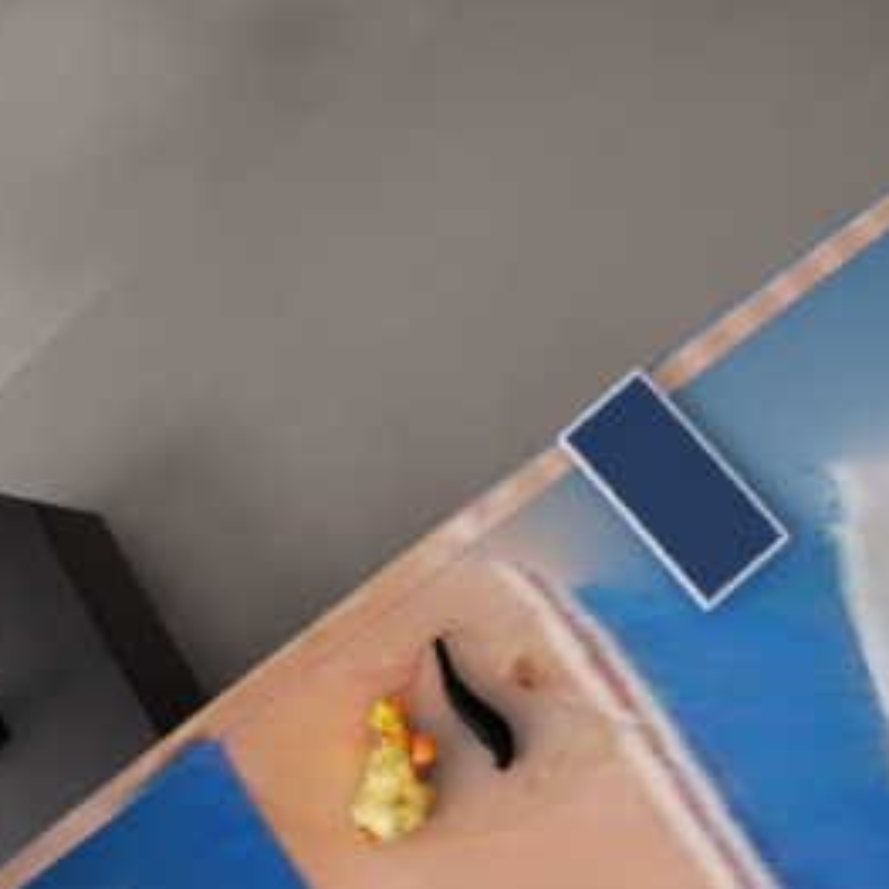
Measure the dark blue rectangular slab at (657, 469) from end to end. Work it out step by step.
Real span ≈ 15.8 cm
Endpoints: (598, 401), (749, 574)
Apparent span = √((749 − 598)² + (574 − 401)²) = 230 px
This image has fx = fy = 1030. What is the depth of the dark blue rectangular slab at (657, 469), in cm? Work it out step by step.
Distance from the camera = focal length × real span ÷ apparent span = 1030 × 15.8 ÷ 230 = 70.8 cm
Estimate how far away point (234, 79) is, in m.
1.738
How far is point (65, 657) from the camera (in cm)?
142.3
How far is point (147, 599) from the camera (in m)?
1.623
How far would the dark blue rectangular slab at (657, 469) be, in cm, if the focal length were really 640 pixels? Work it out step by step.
Distance from the camera = focal length × real span ÷ apparent span = 640 × 15.8 ÷ 230 = 44.0 cm
